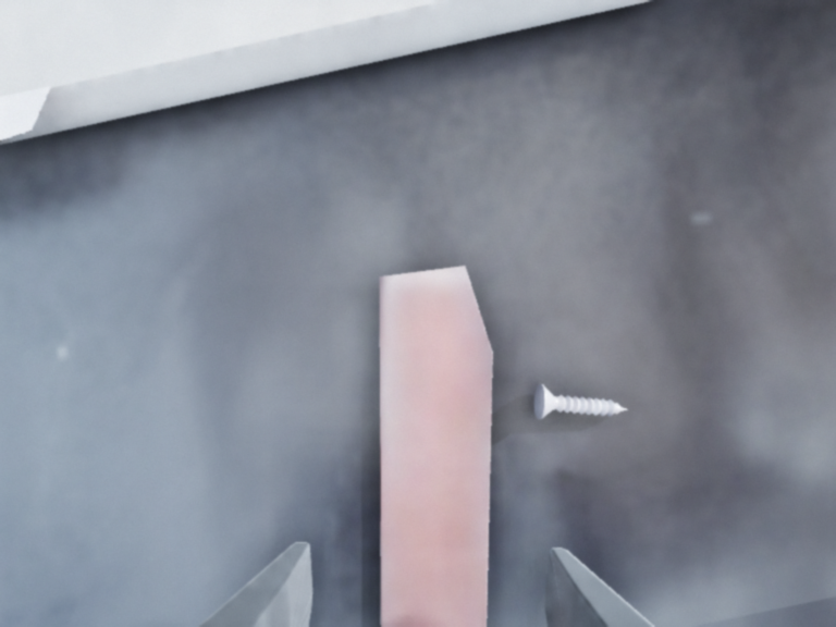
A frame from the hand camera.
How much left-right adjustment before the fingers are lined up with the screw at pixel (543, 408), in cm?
right 2.4 cm
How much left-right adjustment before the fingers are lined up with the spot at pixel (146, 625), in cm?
left 6.3 cm
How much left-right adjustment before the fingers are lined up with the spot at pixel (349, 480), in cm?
left 1.8 cm
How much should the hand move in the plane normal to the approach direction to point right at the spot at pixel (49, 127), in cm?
left 9.0 cm / up 8.4 cm
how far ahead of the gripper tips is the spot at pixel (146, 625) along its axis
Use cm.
about 0.8 cm
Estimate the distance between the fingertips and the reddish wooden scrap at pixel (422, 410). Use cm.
about 3.2 cm
